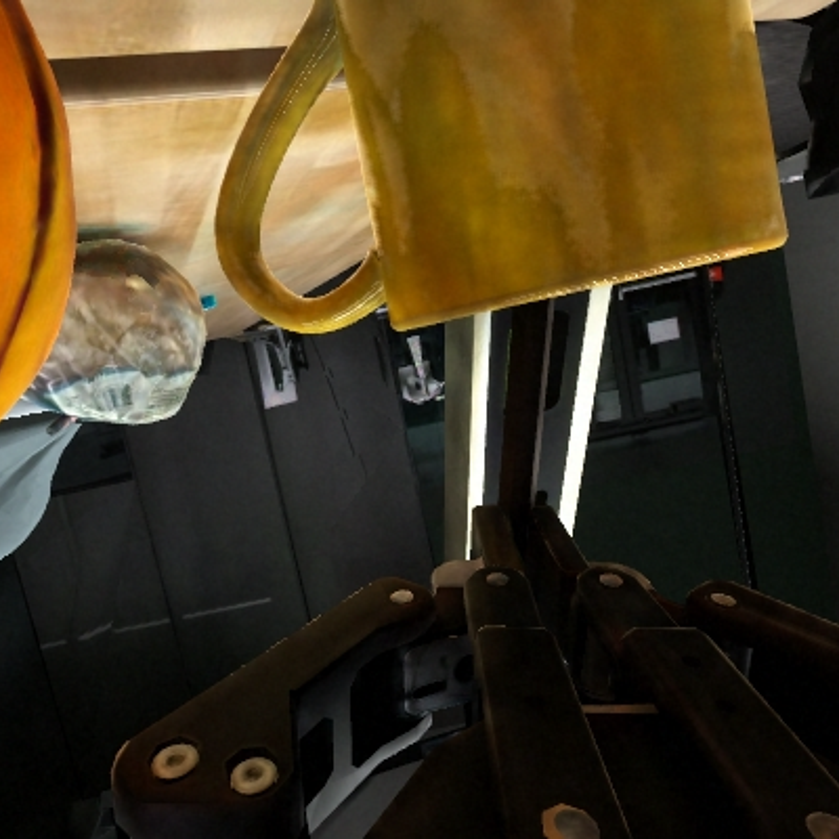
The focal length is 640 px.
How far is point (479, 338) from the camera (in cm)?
16.4
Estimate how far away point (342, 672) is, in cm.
9.6
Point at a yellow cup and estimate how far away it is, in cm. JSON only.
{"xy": [644, 91], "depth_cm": 10.6}
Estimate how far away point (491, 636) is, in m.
0.094
